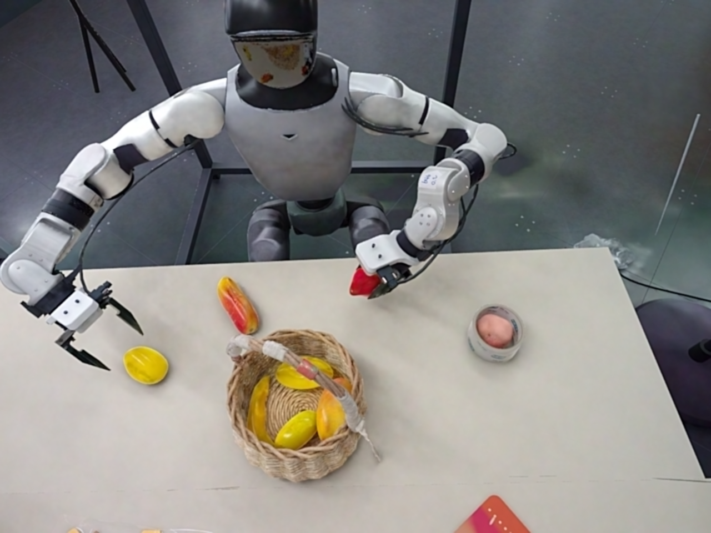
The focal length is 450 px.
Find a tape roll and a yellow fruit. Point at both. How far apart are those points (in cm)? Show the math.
Tape roll: pixel (510, 316), depth ≈ 76.1 cm
Yellow fruit: pixel (141, 360), depth ≈ 73.2 cm
Offset across the image ≈ 60.9 cm
Depth offset = 76.1 - 73.2 = 2.9 cm
Distance = sqrt(offset across the image^2 + depth offset^2) = sqrt(60.9^2 + 2.9^2) = 61.0 cm
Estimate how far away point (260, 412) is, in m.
0.689
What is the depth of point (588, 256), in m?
0.861
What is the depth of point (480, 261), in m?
0.865
